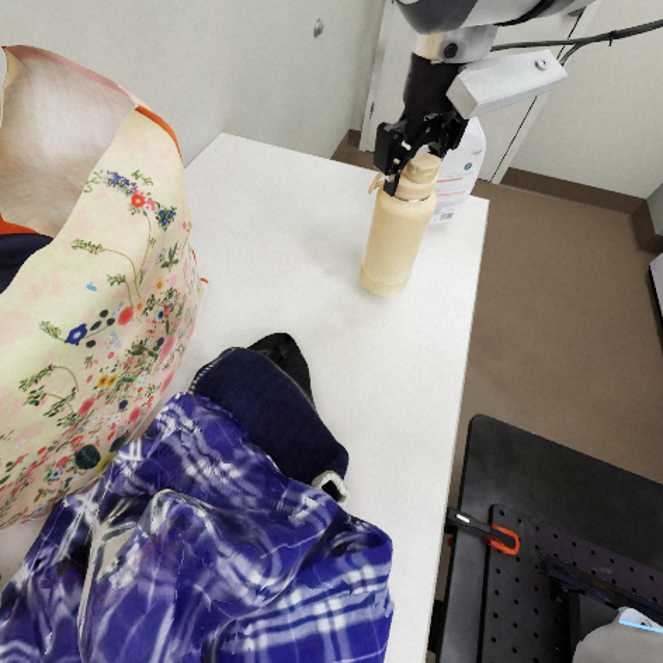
Which one's nearer, the yellow water bottle at (386, 260) or the dark navy cloth at (245, 379)? Answer: The dark navy cloth.
Is it pixel (330, 48) or pixel (238, 138) that's closer to the camera? Answer: Pixel (238, 138).
I'd like the distance from the camera to pixel (281, 233). Answer: 78.6 centimetres.
Tell me the distance from the viewpoint to pixel (579, 634). Answer: 49.8 centimetres.
So which is further, pixel (58, 364) or pixel (253, 481)? Answer: Pixel (253, 481).
i need the depth for pixel (333, 163) Answer: 94.5 centimetres.
How far would I have to move to get from the yellow water bottle at (386, 260) to the dark navy cloth at (245, 379) in a straight line? Answer: 30.5 centimetres.
